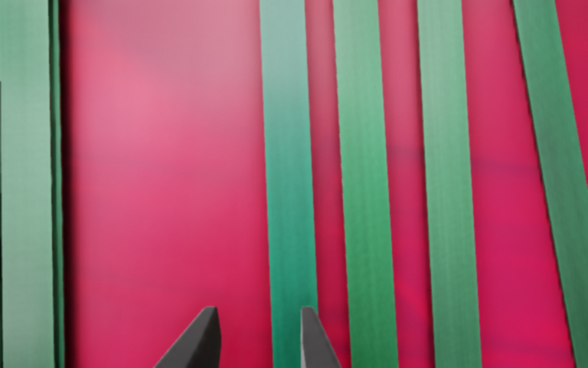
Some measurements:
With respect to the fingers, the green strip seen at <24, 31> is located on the left.
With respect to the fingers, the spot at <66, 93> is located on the left.
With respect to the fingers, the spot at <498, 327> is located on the right.
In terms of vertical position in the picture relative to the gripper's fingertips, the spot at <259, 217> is further up.
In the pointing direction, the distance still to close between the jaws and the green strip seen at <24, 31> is 6.2 centimeters.
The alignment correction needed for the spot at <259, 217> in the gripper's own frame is 0.3 centimeters to the left and 0.7 centimeters up.
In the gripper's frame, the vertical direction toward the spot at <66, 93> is up.
